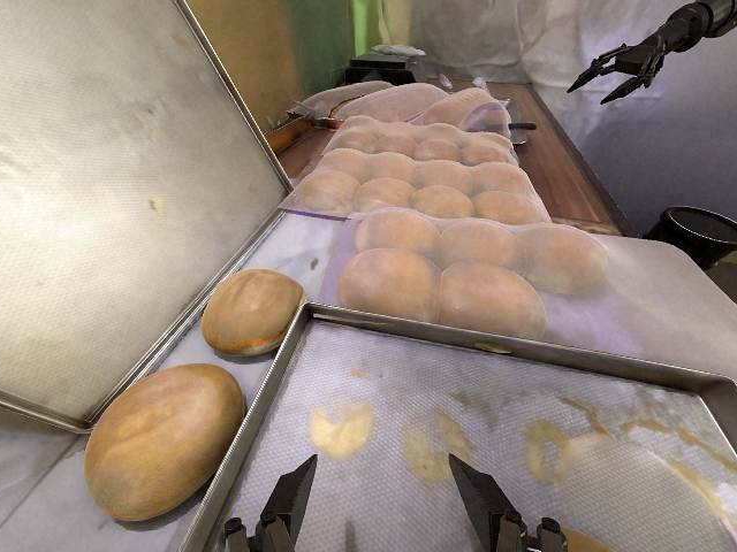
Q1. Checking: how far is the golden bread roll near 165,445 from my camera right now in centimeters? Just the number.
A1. 20.3

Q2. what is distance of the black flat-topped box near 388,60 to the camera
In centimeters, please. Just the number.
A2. 107.7

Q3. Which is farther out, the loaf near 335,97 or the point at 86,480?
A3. loaf near 335,97

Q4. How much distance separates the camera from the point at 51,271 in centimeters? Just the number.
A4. 23.5

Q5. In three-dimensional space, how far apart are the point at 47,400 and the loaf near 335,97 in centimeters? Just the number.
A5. 89.1

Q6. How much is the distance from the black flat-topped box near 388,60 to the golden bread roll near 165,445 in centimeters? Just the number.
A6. 136.6

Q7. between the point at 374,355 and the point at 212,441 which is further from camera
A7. point at 374,355

